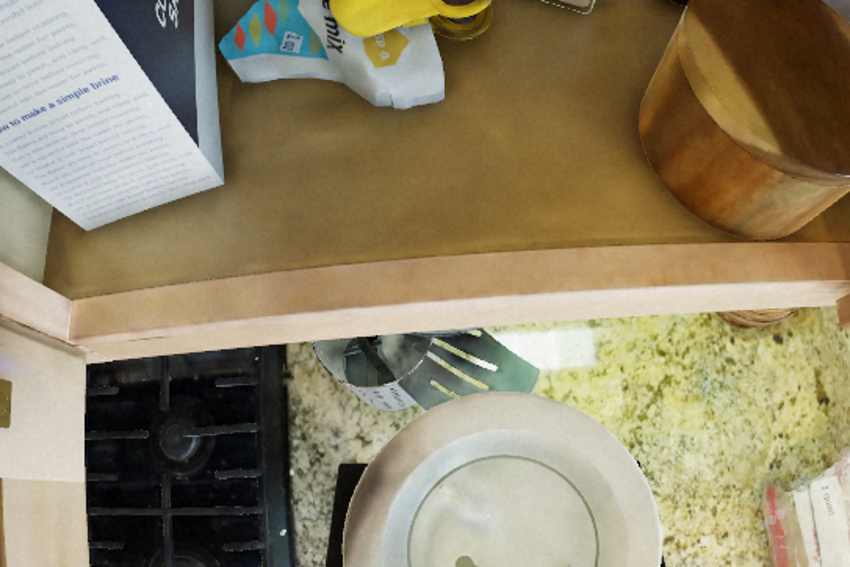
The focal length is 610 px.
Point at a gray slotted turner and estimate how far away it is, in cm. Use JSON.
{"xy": [525, 381], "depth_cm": 52.1}
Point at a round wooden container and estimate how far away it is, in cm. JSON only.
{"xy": [728, 101], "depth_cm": 17.3}
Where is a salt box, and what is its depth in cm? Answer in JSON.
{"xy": [50, 10], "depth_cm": 12.1}
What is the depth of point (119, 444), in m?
0.755
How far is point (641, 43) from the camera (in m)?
0.253
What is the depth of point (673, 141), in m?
0.212
